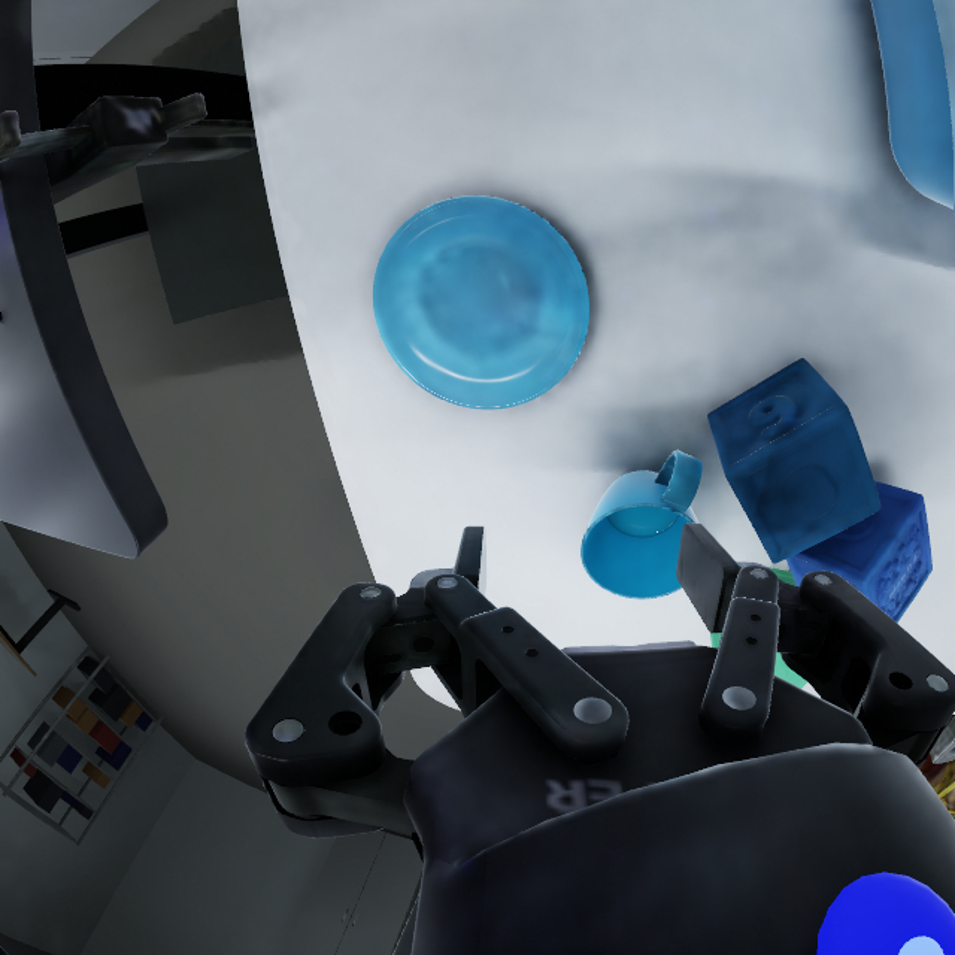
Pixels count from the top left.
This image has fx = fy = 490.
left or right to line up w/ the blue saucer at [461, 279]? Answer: It's left for the blue saucer at [461, 279].
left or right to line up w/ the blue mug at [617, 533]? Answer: It's right for the blue mug at [617, 533].
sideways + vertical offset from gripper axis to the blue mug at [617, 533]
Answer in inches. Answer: The gripper should go 1.3 inches right and 1.2 inches down.
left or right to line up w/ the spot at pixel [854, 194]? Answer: It's right for the spot at pixel [854, 194].
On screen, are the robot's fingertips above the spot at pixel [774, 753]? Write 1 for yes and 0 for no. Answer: 1.
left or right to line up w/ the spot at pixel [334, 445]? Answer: It's left for the spot at pixel [334, 445].
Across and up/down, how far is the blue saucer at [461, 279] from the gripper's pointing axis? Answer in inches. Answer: To center the blue saucer at [461, 279] on the tool axis, the gripper moves 1.9 inches left and 3.7 inches up.
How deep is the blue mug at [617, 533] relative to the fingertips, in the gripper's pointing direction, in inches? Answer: About 3.1 inches.
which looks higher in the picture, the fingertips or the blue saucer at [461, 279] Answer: In the picture, the blue saucer at [461, 279] appears higher than the fingertips.
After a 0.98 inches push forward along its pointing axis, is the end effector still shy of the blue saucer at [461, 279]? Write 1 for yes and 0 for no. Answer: 1
